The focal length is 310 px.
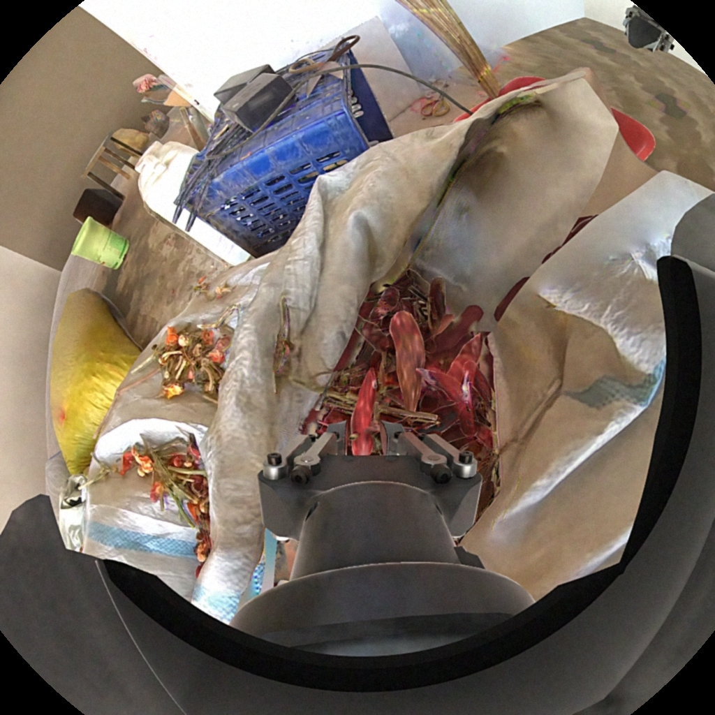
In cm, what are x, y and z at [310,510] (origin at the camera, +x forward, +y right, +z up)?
(9.2, -1.5, -5.0)

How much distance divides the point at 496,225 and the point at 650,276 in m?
0.136

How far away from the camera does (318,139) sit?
0.981 ft

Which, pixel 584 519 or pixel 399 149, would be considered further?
pixel 399 149

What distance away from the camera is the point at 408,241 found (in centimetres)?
24.4

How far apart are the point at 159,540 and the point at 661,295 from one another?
358 mm

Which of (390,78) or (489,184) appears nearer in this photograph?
(489,184)

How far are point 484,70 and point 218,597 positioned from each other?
40.74 inches

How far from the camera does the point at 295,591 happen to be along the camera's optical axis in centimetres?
3.8

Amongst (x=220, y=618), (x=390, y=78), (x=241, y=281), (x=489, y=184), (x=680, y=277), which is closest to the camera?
(x=680, y=277)

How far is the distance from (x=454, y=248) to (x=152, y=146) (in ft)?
3.358

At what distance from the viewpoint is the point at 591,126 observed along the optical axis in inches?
6.33

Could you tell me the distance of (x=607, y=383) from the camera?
0.129 m

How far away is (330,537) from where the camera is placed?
0.215ft

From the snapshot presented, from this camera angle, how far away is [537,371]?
17.8 cm

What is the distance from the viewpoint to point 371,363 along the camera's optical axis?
0.829 ft

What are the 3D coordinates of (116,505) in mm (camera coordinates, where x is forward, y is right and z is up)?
(217, -238, -146)
